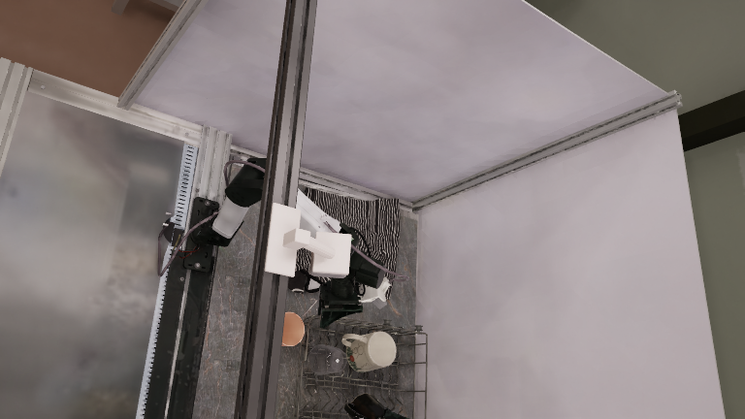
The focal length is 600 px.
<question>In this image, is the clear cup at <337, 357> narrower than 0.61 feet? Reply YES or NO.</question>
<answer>YES</answer>
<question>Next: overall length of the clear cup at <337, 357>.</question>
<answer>0.4 feet</answer>
